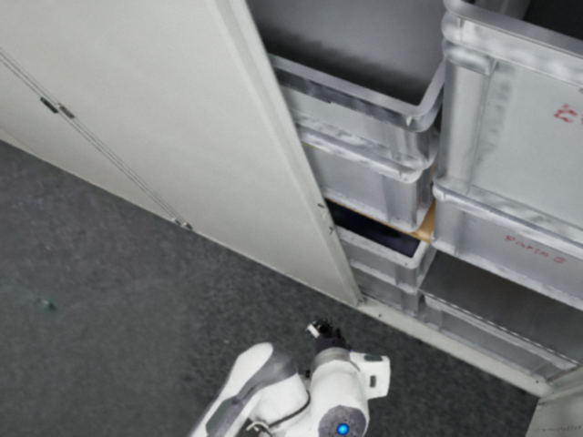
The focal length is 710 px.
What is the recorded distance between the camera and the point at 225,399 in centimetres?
100.9

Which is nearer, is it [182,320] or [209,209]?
[209,209]

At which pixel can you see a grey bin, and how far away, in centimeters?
[514,237], 105.2 centimeters

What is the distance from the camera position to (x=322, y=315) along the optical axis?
92.93 inches

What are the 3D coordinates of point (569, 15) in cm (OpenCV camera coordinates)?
(39.5, -28.9, 101.5)

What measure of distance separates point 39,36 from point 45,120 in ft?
2.460

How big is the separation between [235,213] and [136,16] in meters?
0.962

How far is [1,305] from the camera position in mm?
2564

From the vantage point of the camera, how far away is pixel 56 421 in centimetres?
240.4

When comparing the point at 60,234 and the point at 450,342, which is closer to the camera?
the point at 450,342

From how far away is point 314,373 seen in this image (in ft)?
3.715

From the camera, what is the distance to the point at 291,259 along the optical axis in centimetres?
203.5

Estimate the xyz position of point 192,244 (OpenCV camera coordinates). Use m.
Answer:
(-0.347, 0.091, 2.511)

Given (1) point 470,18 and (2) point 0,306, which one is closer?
(1) point 470,18

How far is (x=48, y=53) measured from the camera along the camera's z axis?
119.0 centimetres

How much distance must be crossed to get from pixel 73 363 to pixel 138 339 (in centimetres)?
24.1

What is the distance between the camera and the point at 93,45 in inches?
40.37

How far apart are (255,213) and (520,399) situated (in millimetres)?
1109
